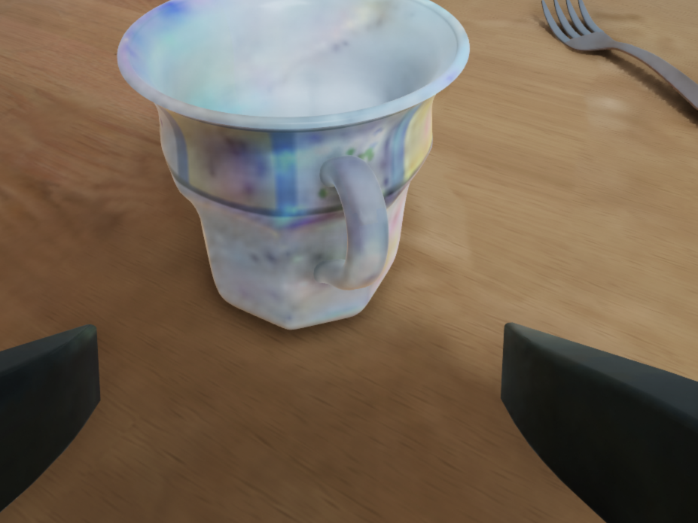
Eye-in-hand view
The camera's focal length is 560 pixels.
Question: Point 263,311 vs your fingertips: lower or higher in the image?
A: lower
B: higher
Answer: B

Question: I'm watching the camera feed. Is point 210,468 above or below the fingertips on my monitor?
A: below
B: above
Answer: A

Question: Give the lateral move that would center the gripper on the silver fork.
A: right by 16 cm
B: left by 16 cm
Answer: A

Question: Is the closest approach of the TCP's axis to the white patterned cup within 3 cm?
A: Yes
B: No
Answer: B

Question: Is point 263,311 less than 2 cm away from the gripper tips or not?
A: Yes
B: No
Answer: B

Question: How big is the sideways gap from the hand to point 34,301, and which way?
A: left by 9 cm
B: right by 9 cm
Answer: A

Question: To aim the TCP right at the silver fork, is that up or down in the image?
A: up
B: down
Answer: A

